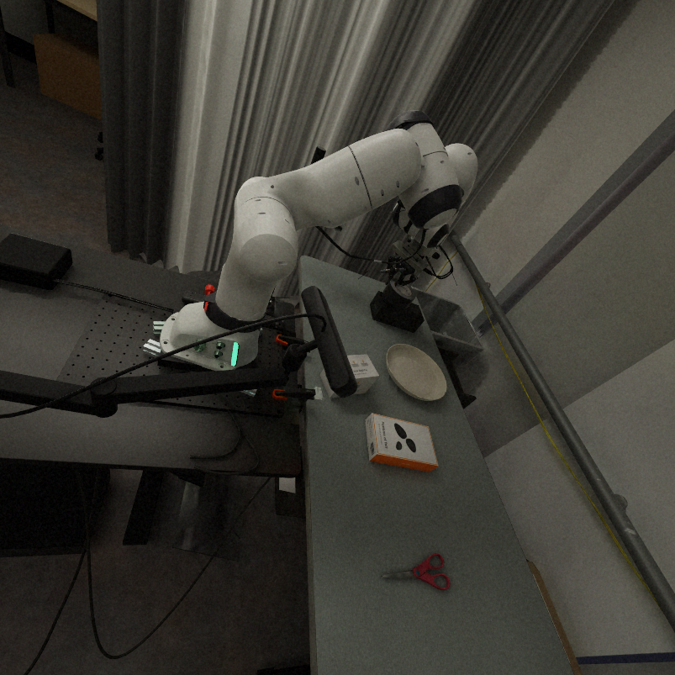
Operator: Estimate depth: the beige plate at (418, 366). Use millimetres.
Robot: 1203 mm
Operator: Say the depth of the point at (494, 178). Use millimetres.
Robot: 1972 mm
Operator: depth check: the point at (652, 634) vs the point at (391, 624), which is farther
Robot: the point at (652, 634)
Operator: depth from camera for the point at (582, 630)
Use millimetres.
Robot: 868 mm
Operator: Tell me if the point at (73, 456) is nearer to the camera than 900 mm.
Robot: yes
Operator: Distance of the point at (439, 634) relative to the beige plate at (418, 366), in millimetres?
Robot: 769 mm
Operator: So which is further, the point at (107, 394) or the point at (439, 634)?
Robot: the point at (439, 634)
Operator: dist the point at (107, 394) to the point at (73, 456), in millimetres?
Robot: 349 mm
